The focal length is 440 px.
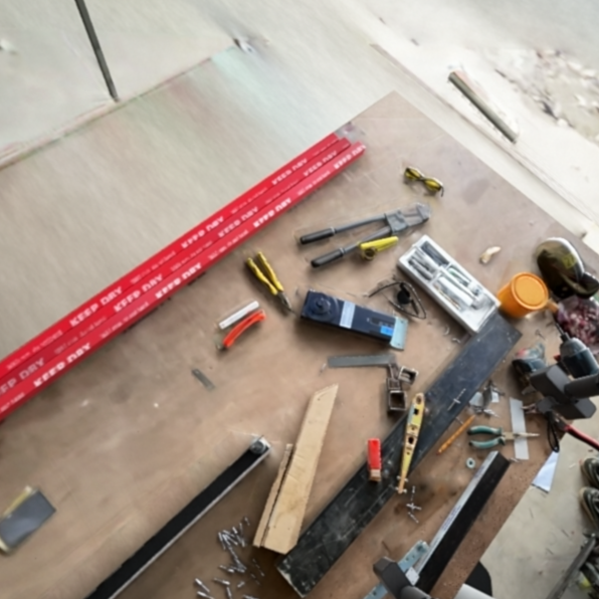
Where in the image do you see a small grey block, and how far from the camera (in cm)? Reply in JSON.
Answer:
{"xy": [36, 517], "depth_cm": 109.7}

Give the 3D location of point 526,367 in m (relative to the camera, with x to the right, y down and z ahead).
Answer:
(0.690, 0.205, 1.337)

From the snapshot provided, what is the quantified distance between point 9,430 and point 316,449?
77.8cm

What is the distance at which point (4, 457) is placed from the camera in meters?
1.138

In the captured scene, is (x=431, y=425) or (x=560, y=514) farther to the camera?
(x=560, y=514)

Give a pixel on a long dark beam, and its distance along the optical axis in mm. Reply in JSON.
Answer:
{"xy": [356, 516], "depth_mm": 1138}

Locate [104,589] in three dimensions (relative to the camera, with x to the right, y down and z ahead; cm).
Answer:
(-44.8, 66.5, 106.2)

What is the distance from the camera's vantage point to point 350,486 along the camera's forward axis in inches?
45.72

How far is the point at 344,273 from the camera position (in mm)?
1432

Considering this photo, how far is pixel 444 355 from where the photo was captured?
1.371 meters

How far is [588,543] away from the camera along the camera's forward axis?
77.97 inches

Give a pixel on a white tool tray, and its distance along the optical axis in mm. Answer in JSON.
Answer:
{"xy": [466, 322], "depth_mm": 1382}

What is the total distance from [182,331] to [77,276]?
121.5 centimetres

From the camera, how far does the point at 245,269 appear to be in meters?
1.396

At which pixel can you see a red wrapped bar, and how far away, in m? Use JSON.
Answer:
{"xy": [306, 188], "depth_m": 1.485}

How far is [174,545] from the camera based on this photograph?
1.112 metres

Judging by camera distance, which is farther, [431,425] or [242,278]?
[242,278]

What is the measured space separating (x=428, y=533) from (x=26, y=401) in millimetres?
1107

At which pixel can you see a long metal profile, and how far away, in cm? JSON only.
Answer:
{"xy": [443, 546], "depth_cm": 113.8}

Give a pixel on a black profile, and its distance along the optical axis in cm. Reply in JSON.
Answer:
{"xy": [160, 545], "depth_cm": 110.5}

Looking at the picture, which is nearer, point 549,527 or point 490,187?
point 490,187

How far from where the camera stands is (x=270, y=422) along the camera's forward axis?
4.068ft

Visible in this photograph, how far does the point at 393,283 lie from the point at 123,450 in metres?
0.901
